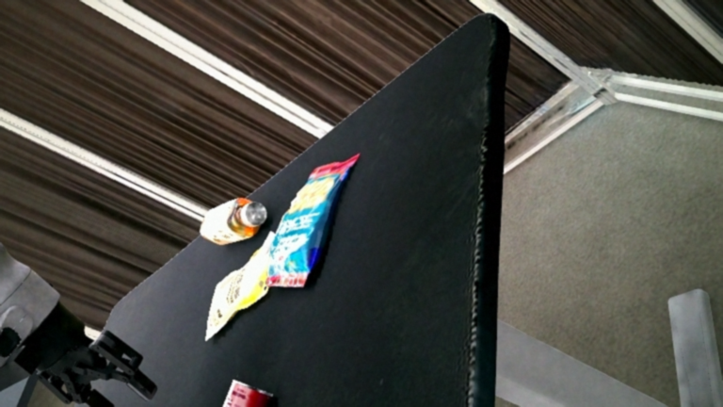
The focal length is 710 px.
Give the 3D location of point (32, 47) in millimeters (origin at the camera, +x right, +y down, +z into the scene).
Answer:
(-805, -381, 1726)

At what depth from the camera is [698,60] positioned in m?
1.217

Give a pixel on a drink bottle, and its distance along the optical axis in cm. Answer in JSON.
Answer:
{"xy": [232, 225], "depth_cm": 117.8}

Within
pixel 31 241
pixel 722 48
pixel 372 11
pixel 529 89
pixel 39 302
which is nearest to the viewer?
pixel 39 302

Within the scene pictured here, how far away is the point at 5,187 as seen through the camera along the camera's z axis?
1.941 m

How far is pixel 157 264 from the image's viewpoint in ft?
7.038

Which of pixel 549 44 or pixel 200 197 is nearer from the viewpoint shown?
pixel 549 44

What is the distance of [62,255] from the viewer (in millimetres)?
2032

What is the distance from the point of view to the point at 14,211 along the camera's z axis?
196.3 centimetres

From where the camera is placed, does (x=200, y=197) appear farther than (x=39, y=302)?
Yes

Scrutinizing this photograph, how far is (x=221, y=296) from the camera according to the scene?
3.733 feet

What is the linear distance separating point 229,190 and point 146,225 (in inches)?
10.75

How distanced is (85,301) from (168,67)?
30.81 inches

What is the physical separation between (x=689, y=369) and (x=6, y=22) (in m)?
1.647

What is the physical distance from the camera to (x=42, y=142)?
195.2 centimetres

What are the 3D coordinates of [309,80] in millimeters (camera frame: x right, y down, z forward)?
(-130, -306, 1755)

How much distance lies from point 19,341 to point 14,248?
1.332 meters

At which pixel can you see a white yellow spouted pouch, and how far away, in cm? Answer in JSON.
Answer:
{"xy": [225, 301], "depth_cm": 111.3}

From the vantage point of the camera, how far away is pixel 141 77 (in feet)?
5.839
